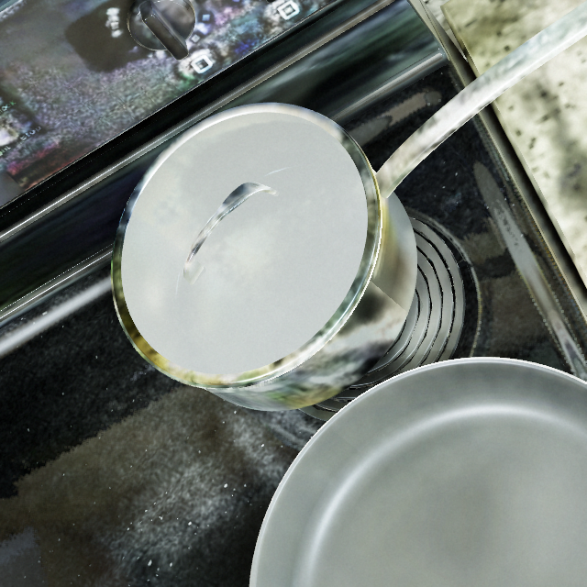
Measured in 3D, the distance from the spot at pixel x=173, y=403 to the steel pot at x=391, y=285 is 22.6 cm.
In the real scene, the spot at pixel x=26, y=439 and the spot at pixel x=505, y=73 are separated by 51.6 cm, point to point.
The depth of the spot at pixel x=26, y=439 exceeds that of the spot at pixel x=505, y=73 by 25.5 cm.
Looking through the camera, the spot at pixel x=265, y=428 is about 113.7 cm away.
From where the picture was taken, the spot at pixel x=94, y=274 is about 124.7 cm away.
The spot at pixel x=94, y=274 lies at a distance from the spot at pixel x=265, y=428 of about 21.9 cm.
